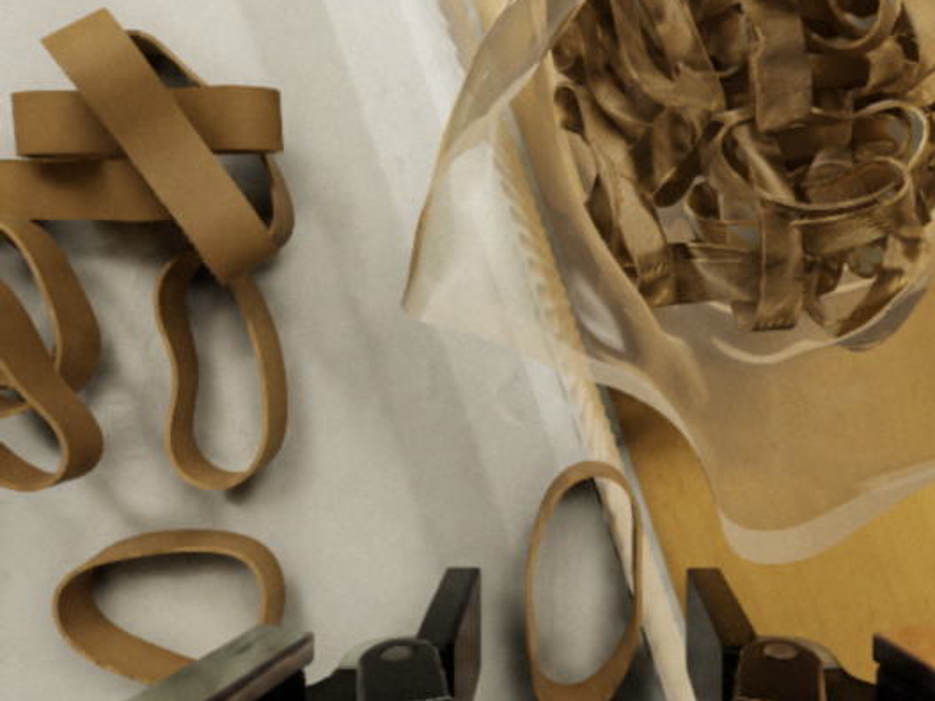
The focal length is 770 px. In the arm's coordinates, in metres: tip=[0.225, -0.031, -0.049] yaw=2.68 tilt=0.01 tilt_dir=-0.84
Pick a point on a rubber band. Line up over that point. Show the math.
Rubber band: pixel (178, 334)
Where the gripper would land: (582, 587)
Gap right in the image: about -0.092 m
Gap up in the image: about 0.057 m
Image right, in the arm's axes = (cos(yaw), sin(yaw)) = (cos(2.68), sin(2.68)) = (-0.895, 0.445)
Image up, in the arm's axes = (-sin(yaw), cos(yaw)) = (-0.445, -0.895)
Move = gap right * image right + gap up * image up = -0.092 * (-0.895, 0.445) + 0.057 * (-0.445, -0.895) = (0.057, -0.092) m
New position = tip + move = (0.225, -0.031) + (0.057, -0.092) = (0.282, -0.123) m
Length of the move = sqrt(0.057^2 + (-0.092)^2) = 0.108 m
Already lined up (within 0.02 m)? 0.108 >= 0.02, so no
